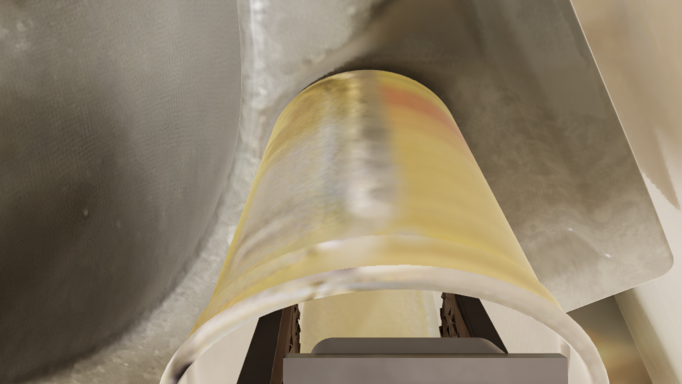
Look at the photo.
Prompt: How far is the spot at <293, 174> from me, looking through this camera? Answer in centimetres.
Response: approximately 14.7 centimeters

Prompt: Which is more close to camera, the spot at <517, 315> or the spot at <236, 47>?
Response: the spot at <517, 315>

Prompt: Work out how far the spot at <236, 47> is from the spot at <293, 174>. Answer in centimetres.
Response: approximately 15.7 centimeters

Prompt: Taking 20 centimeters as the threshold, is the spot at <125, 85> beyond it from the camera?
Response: yes

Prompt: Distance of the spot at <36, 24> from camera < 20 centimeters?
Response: no

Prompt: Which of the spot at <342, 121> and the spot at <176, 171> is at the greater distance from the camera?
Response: the spot at <176, 171>

